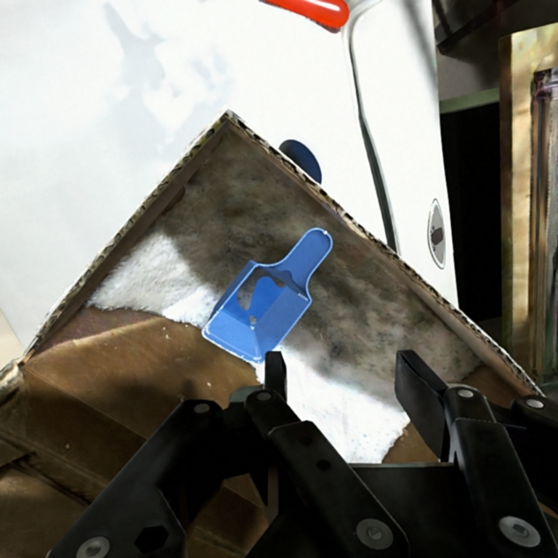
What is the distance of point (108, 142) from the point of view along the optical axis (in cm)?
38.3

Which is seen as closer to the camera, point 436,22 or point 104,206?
point 104,206

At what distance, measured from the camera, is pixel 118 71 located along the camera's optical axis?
14.32 inches

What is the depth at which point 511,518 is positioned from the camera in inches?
2.77

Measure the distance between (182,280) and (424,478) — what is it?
268 millimetres

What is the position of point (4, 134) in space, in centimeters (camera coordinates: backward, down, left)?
(-37.2, -13.7, 26.1)

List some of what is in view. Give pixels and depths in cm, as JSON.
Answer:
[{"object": "blue scoop", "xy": [289, 300], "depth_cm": 34.8}, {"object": "white appliance", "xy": [407, 81], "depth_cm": 43.5}]

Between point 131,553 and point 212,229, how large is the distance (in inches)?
10.46

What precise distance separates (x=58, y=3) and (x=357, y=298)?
0.37 meters

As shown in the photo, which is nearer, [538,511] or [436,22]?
[538,511]

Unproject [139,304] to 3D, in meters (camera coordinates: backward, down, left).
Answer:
(-0.304, 0.020, 0.109)

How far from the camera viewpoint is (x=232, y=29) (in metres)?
0.36

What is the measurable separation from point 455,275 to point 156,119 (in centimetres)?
78.3

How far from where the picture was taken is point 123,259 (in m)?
0.26

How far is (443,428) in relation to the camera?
0.12 metres

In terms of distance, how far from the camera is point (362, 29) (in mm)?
389

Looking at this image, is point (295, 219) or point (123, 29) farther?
point (123, 29)

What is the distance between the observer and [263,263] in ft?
1.14
